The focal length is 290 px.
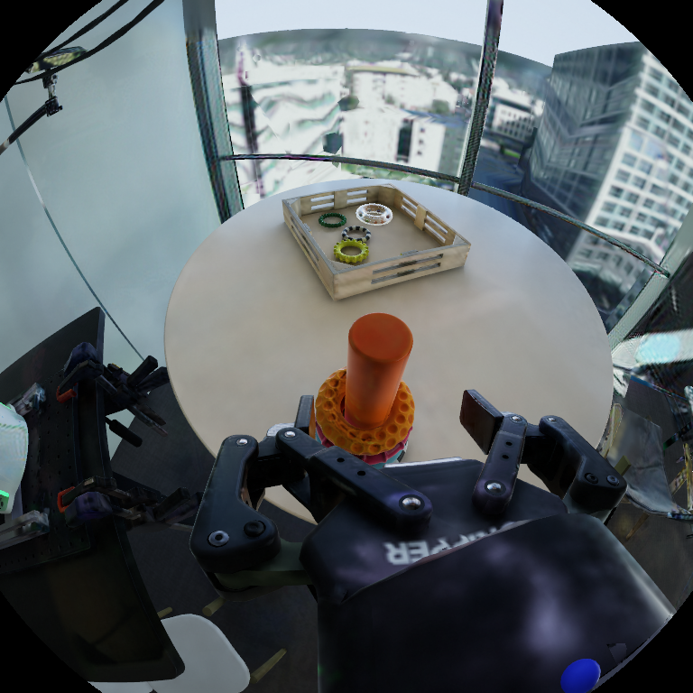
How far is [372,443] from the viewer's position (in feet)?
0.740

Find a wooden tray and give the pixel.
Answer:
[388, 256]

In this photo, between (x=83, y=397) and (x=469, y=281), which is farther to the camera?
(x=469, y=281)

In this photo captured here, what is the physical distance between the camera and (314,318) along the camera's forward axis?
0.441 meters

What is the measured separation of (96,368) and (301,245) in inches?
16.74

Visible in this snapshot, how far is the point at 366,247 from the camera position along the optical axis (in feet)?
1.738

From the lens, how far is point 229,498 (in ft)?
0.238

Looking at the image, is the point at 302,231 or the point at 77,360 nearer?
the point at 77,360

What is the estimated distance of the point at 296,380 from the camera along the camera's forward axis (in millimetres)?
375

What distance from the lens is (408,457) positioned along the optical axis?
1.037ft

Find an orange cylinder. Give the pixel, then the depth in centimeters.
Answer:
[373,359], 16.4 centimeters

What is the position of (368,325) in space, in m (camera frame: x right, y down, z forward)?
(0.014, -0.013, 0.178)

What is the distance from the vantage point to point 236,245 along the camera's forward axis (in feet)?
1.843

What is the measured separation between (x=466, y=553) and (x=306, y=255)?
1.798 ft

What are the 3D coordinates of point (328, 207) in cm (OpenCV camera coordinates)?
(-4.4, -33.0, 63.7)

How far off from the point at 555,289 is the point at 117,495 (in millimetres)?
847

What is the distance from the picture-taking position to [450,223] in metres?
0.644

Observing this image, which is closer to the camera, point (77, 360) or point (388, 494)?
point (388, 494)

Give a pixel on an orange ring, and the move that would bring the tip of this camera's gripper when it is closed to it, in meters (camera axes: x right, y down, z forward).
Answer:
(329, 387), offset (-0.039, 0.005, 0.083)

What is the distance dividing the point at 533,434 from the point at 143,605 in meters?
0.393
